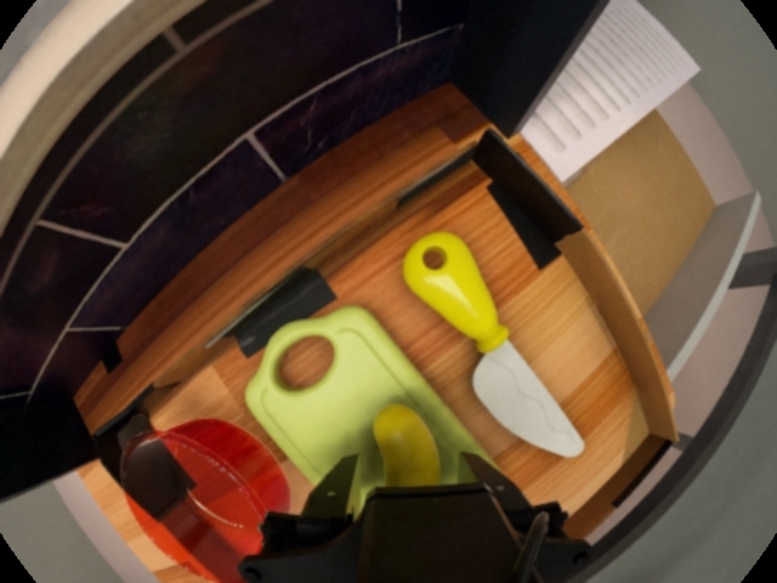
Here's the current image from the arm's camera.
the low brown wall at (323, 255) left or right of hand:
left
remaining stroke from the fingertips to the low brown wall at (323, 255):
9 millimeters
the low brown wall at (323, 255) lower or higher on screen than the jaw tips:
higher
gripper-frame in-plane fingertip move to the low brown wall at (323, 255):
left 38 millimeters, up 99 millimeters
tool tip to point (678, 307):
283 millimeters
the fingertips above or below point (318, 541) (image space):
above
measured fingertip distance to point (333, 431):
41 millimeters
